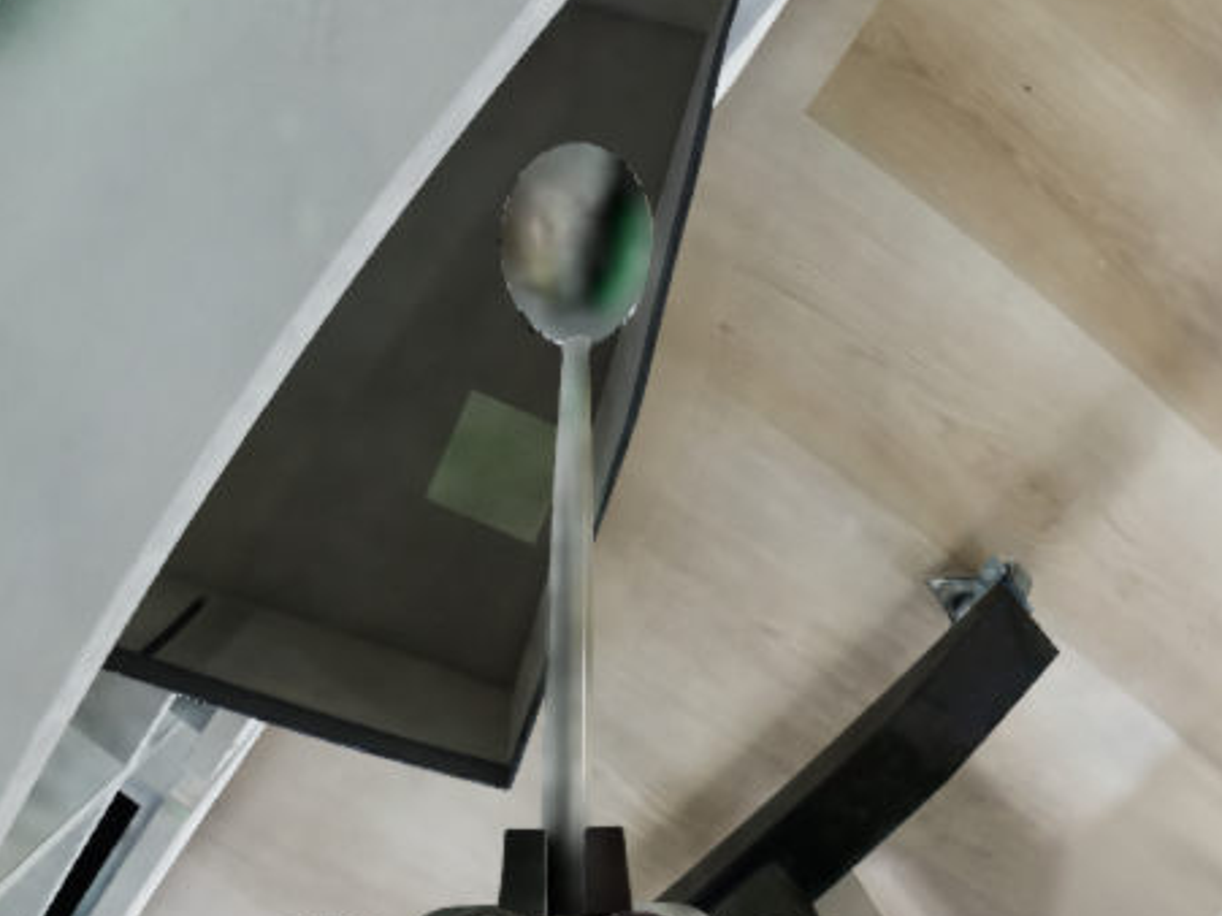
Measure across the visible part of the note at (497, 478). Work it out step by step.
Physical size: about 4.9 cm
Endpoints: (479, 521), (526, 412)
Size in pixels = sqrt((526 - 479)^2 + (521 - 412)^2) = 119 px
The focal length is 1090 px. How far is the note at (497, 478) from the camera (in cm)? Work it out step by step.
Distance = focal length * physical size / size in pixels = 1090 * 4.9 / 119 = 44.9 cm
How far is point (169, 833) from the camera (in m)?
0.504
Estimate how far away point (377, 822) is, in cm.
88.8
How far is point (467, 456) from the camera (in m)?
0.451
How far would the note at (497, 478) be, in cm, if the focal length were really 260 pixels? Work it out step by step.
Distance = focal length * physical size / size in pixels = 260 * 4.9 / 119 = 10.7 cm
